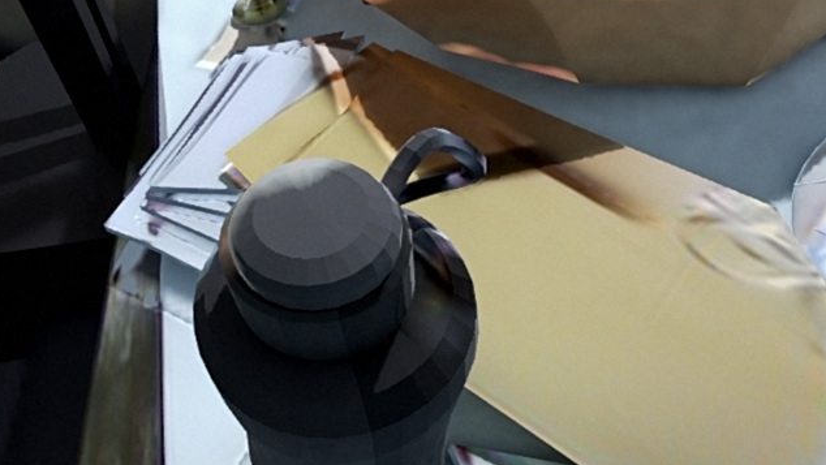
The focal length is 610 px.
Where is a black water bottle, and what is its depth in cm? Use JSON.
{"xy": [382, 420], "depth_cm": 16.1}
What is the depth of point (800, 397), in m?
0.282
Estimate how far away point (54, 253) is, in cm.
104.6
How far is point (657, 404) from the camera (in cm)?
28.6
